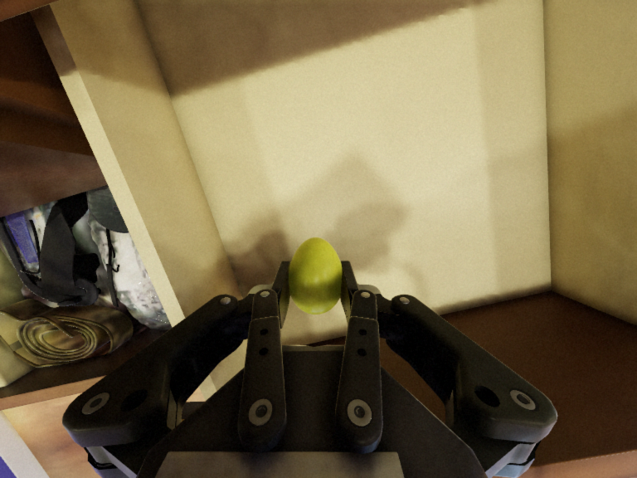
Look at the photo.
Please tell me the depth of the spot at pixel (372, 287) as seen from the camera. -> 12.0 centimetres
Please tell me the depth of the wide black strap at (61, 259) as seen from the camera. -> 24.5 centimetres
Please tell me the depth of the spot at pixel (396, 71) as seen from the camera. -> 15.6 centimetres
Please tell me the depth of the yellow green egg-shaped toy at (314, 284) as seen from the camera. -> 12.6 centimetres
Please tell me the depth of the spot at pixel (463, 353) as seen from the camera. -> 7.2 centimetres
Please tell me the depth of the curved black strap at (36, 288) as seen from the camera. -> 27.0 centimetres
